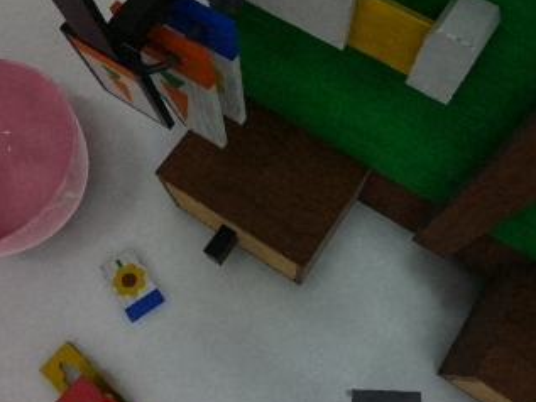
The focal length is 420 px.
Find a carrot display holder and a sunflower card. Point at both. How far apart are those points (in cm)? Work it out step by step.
Carrot display holder: pixel (83, 27), depth ≈ 14.2 cm
Sunflower card: pixel (132, 276), depth ≈ 33.5 cm
Gap in the image plane ≈ 10.8 cm
Depth gap = 33.5 − 14.2 = 19.3 cm
Distance = √(gap in the image plane² + depth gap²) = √(10.8² + 19.3²) = 22.1 cm
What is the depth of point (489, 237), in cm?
27.8
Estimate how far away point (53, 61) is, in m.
0.397
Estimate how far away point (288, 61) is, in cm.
24.2
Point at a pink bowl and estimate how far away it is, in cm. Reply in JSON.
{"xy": [7, 151], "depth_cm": 36.0}
